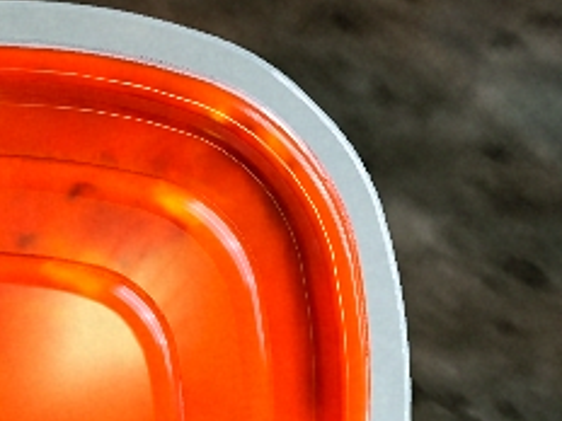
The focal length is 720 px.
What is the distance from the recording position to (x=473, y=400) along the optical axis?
0.234 m

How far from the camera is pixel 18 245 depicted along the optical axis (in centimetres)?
13.7

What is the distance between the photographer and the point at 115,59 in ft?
0.424

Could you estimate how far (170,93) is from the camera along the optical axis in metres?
0.129

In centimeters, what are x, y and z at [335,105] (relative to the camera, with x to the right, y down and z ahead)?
(1.6, -3.1, 22.8)

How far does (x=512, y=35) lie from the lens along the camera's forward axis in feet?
0.750

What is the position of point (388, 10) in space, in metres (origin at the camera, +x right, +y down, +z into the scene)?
(0.031, -0.059, 0.227)

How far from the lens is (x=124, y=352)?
13.4 centimetres

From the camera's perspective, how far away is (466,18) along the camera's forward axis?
0.228 metres

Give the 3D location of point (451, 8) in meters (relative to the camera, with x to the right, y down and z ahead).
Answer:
(0.050, -0.059, 0.227)

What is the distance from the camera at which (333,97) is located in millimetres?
227

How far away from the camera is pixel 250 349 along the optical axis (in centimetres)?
14.1
